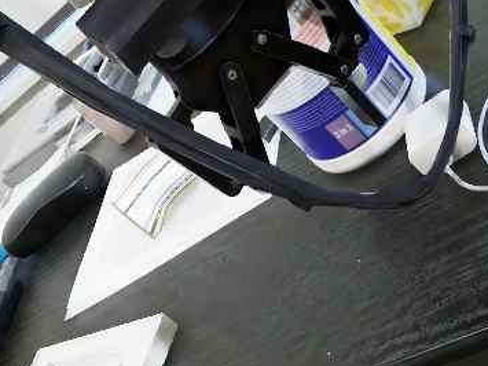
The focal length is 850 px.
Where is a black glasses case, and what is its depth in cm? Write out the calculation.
Pixel: (58, 209)
Edge pixels: (5, 251), (97, 159)
Apparent size = √((97 - 5)² + (251 - 159)²) = 130 px
Real size ≈ 16.6 cm
Distance from the camera = focal length × real size / apparent size = 850 × 16.6 / 130 = 108.5 cm
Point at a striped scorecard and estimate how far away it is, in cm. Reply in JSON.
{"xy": [146, 200], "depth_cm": 88.3}
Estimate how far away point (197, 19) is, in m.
0.440
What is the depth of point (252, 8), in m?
0.474
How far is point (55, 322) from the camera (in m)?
0.911
